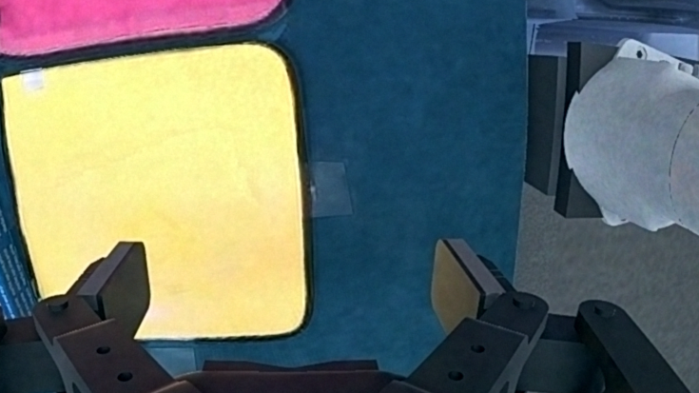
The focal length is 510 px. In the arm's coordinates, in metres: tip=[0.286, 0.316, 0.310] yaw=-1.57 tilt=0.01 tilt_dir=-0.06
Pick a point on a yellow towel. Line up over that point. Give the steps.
Yellow towel: at (238, 235)
Where the gripper would land: (289, 123)
Gap right in the picture ≈ -0.050 m
Gap up in the picture ≈ -0.105 m
Picture right, in the arm's axes = (cos(yaw), sin(yaw)) = (cos(-1.57), sin(-1.57)) = (0.001, -1.000)
Picture up, in the arm's axes = (-sin(yaw), cos(yaw)) = (1.000, 0.001)
Move = gap right × picture right + gap up × picture up = -0.050 × (0.001, -1.000) + (-0.105) × (1.000, 0.001) = (-0.105, 0.050) m
Goal = tip + move = (0.286, 0.316) + (-0.105, 0.050) = (0.181, 0.366) m
Length of the move = √((-0.105)² + 0.050²) = 0.116 m
Lined up to begin with (within 0.02 m)? 0.116 ≥ 0.02, so no
